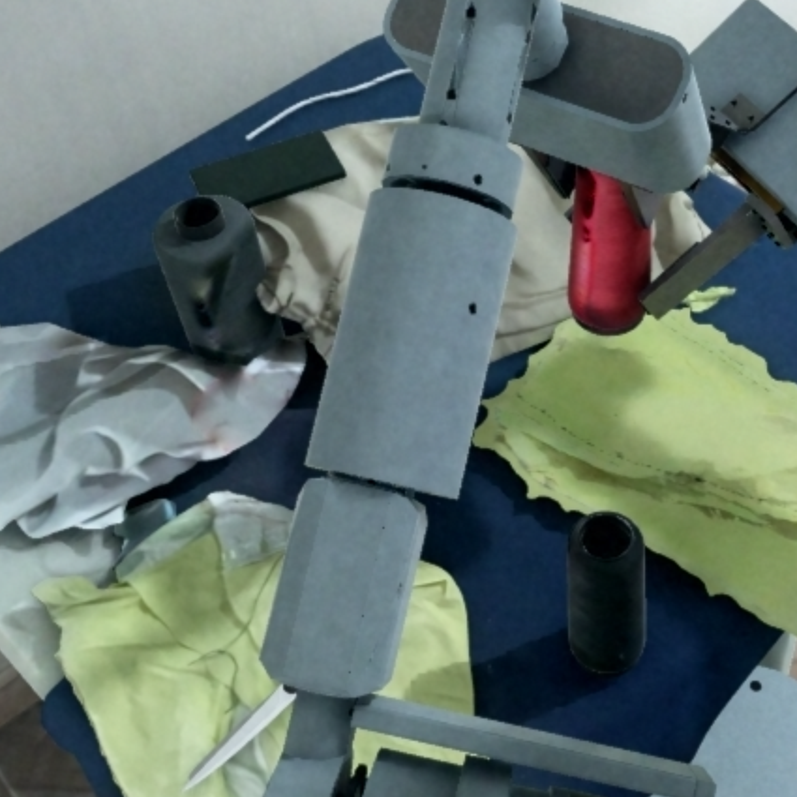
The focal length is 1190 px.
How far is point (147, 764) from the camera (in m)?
0.759
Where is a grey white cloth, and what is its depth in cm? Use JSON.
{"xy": [59, 422], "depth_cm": 89.4}
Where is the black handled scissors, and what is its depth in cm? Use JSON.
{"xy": [220, 754], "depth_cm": 74.1}
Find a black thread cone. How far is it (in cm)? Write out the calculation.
Pixel: (621, 587)
Edges: (568, 594), (644, 594)
Size in pixels = 644 − 568 = 76 px
Actual size ≈ 4.8 cm
Distance = focal length × actual size / size in pixels = 1190 × 4.8 / 76 = 75.2 cm
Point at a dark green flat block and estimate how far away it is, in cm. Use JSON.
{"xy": [252, 184], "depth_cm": 95.1}
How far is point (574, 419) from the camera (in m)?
0.909
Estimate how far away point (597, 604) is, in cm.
73.2
